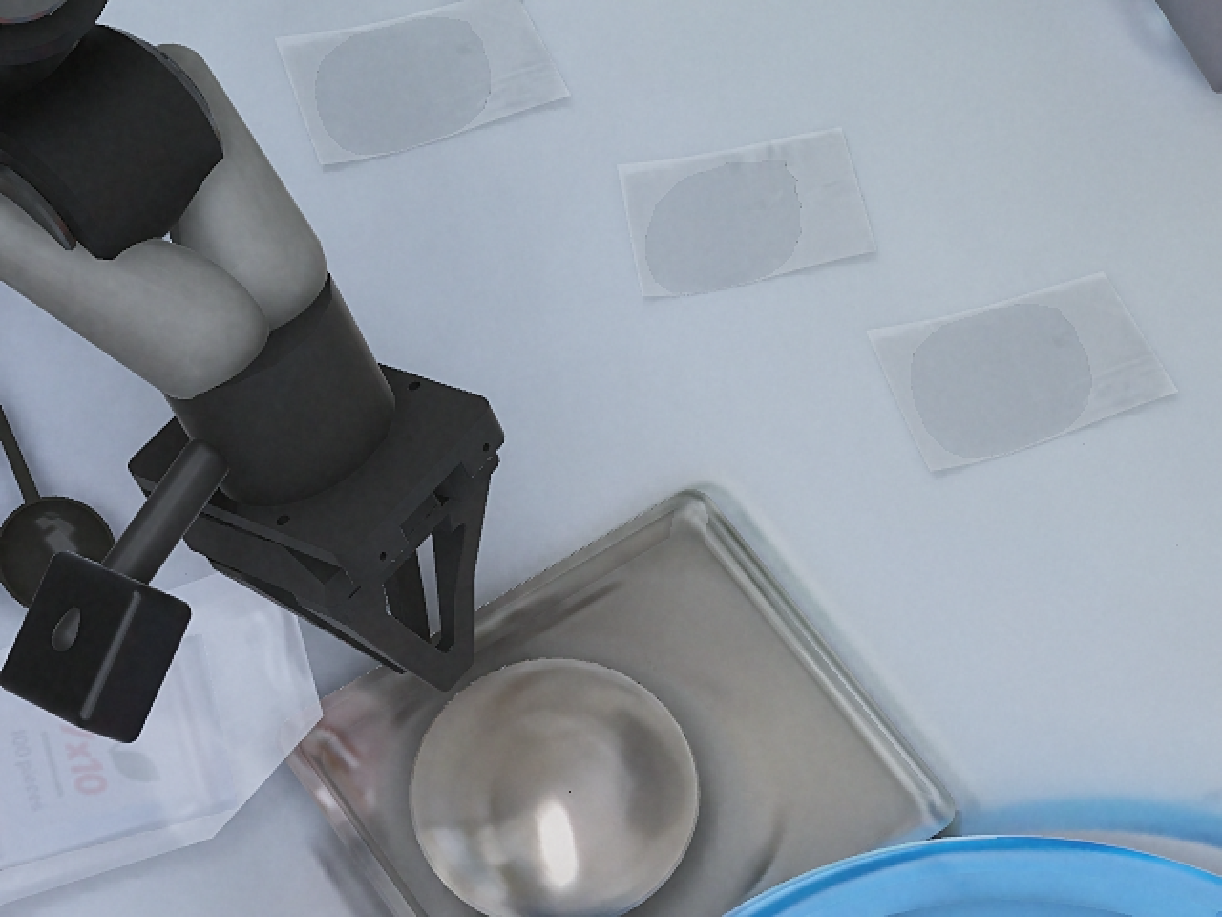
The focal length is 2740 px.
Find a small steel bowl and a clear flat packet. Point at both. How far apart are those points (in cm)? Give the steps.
Small steel bowl: at (489, 789), depth ≈ 86.5 cm
Clear flat packet: at (1089, 363), depth ≈ 95.9 cm
Gap in the image plane ≈ 24.8 cm
Depth gap = 95.9 - 86.5 = 9.4 cm
Distance = √(gap in the image plane² + depth gap²) = √(24.8² + 9.4²) = 26.5 cm
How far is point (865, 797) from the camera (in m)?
0.875
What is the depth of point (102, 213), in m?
0.719
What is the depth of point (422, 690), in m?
0.883
